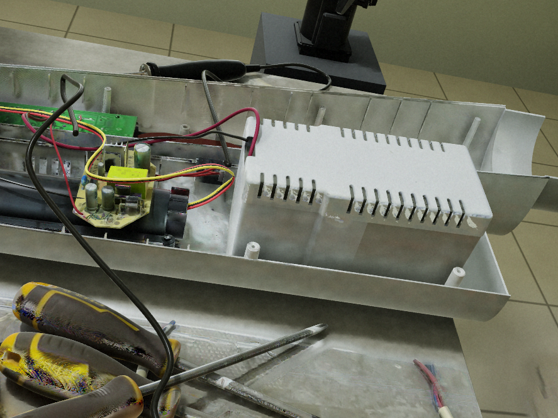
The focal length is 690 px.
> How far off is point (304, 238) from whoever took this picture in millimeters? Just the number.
436
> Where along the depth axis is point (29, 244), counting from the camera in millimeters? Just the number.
421
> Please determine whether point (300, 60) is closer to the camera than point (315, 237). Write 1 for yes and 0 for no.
0
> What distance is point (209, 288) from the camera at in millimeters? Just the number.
472
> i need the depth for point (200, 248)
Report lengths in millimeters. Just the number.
494
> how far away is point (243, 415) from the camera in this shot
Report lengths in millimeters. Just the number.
400
